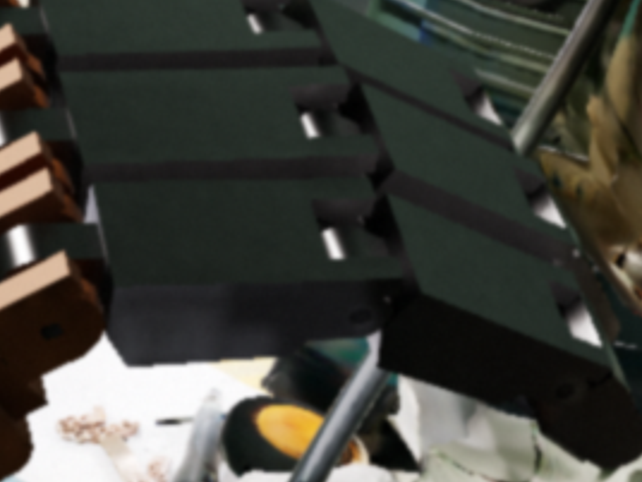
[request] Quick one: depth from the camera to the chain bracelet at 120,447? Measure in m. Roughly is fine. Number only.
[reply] 1.02
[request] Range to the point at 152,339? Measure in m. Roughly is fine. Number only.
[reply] 0.44
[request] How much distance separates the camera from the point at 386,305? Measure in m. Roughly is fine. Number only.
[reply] 0.45
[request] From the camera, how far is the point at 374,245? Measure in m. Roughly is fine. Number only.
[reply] 0.46
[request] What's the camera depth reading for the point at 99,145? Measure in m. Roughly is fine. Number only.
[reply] 0.46
